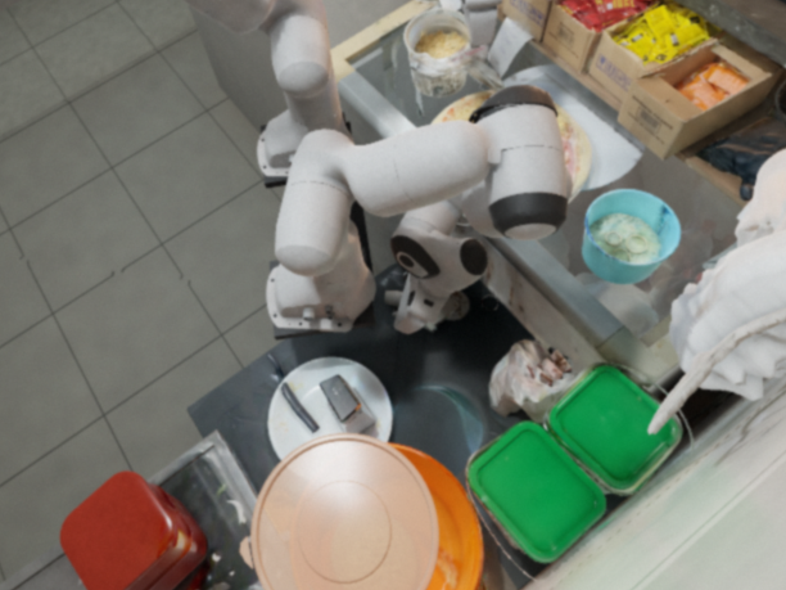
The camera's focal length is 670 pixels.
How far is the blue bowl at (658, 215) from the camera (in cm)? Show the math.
Real size ≈ 18.1 cm
Edge pixels: (631, 188), (631, 283)
Size in pixels = 283 − 188 = 95 px
Distance = focal length × real size ÷ size in pixels = 670 × 18.1 ÷ 95 = 127.7 cm
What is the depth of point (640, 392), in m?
1.175
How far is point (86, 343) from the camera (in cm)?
237.5
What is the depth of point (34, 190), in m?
2.762
